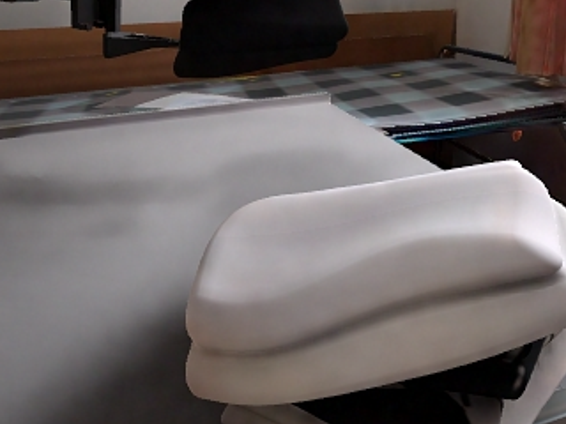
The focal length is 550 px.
The range from the camera to the white garment @ (487, 227) is 20.1 cm.
Of the two, the black shirt @ (230, 30) and pixel (41, 384), the one nearest the camera is pixel (41, 384).
Looking through the camera, pixel (344, 57) is about 204.2 cm away.
From the viewpoint of this photo, pixel (365, 22) is 203.3 cm away.
Checking pixel (481, 382) against pixel (276, 170), the one with less depth is pixel (481, 382).
The distance from the camera to pixel (140, 276) is 43.3 cm.
Pixel (512, 310) appears at a camera distance of 18.0 cm.
